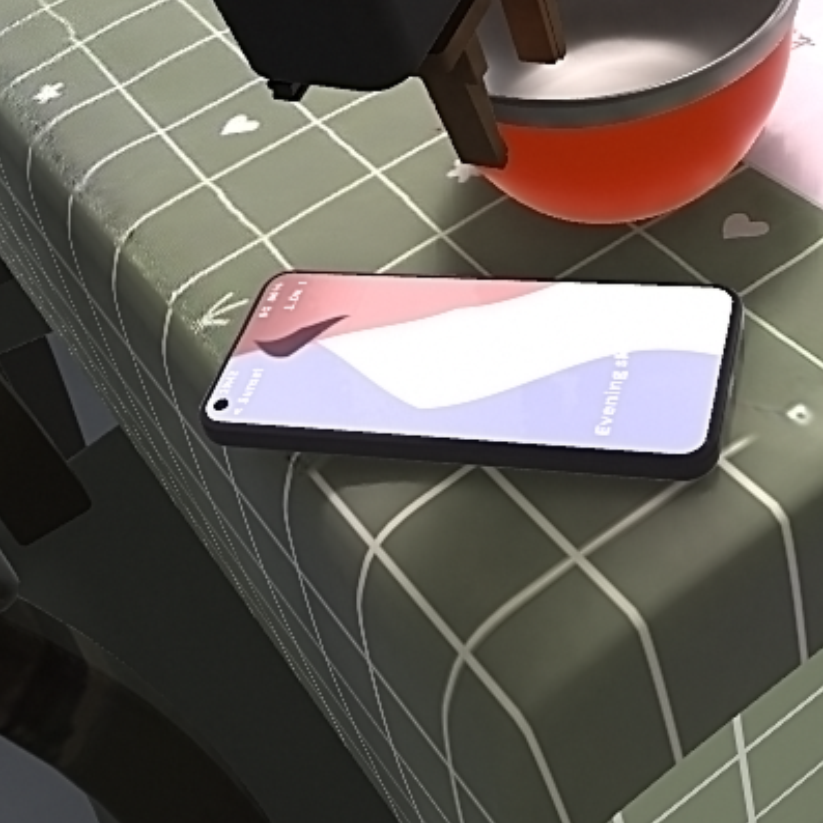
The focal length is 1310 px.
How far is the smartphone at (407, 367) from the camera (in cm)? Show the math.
Real size ≈ 15.7 cm
Edges: (224, 359), (733, 384)
Apparent size = √((733 − 224)² + (384 − 359)²) = 510 px
Distance from the camera = focal length × real size ÷ apparent size = 1310 × 15.7 ÷ 510 = 40.3 cm
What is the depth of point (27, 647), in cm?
46.3
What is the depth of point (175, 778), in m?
0.549
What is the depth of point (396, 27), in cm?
27.7
